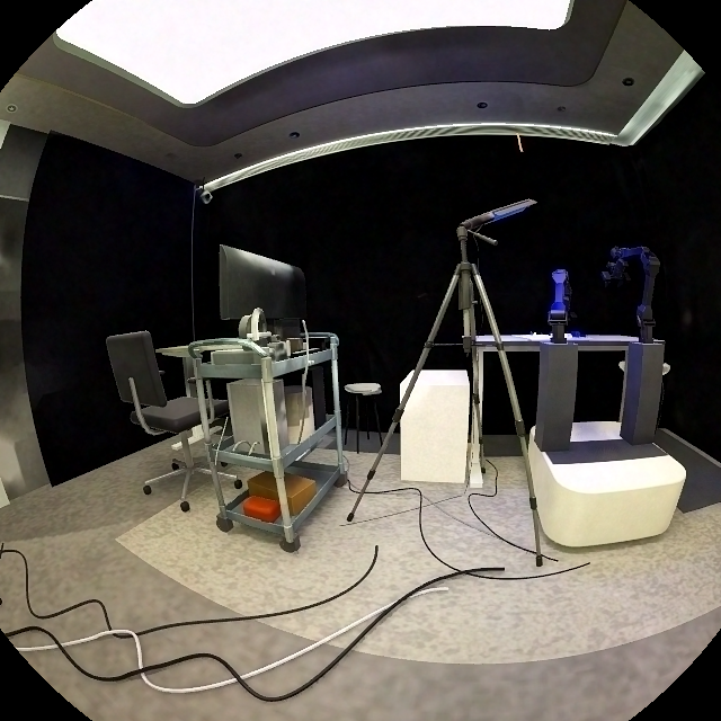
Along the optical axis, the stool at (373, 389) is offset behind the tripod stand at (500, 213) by 0.85 metres.
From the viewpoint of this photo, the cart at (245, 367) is 0.99 metres away.
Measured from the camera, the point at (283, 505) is 1.00 metres away.
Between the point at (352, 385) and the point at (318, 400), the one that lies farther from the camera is the point at (352, 385).
